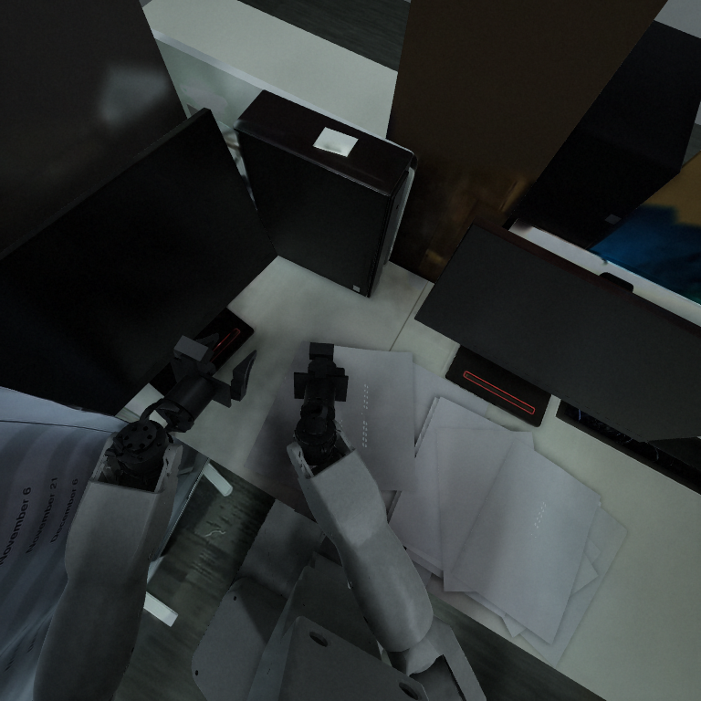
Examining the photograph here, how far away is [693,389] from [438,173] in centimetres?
49.5

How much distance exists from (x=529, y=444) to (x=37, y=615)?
90.8 centimetres

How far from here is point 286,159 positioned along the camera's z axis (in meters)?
0.542

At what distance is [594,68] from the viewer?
1.221ft

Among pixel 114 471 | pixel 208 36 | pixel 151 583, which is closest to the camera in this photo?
pixel 114 471

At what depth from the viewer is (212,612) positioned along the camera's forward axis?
1212 millimetres

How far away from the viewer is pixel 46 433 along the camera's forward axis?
38.5cm

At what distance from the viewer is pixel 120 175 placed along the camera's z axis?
0.422 metres

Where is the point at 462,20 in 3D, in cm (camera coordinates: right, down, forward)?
(13.1, -38.7, 39.4)

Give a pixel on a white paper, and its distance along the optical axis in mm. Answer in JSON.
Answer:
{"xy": [469, 491], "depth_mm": 682}

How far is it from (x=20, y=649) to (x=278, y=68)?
4.864 feet

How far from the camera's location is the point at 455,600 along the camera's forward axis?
0.635m

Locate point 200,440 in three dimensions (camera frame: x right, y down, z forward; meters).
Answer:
(-0.311, 0.186, 0.696)

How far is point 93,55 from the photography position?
1.764 feet

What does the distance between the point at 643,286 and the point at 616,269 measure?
5.2cm

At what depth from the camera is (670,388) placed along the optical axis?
1.582 ft

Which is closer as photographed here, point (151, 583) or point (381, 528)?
point (381, 528)

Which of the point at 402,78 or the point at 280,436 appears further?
the point at 280,436
